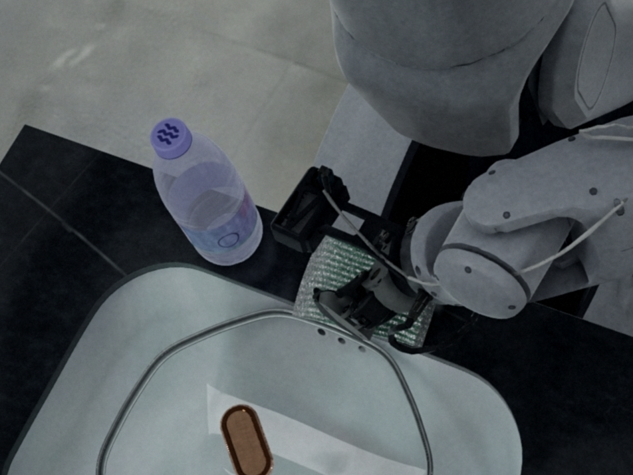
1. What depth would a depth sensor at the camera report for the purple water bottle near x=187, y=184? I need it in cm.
Around 104.4 centimetres.
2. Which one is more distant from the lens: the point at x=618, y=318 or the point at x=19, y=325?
The point at x=618, y=318.
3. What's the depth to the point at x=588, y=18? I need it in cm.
Around 111.6 centimetres.
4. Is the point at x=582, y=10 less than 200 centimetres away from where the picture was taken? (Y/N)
Y.
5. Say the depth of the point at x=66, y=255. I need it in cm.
Around 121.9 centimetres.
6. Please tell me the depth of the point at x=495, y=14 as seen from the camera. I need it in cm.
Around 98.7 centimetres.
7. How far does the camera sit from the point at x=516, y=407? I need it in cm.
Around 105.7 centimetres.
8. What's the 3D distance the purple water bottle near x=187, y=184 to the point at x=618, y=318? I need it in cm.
Around 68.7 centimetres.
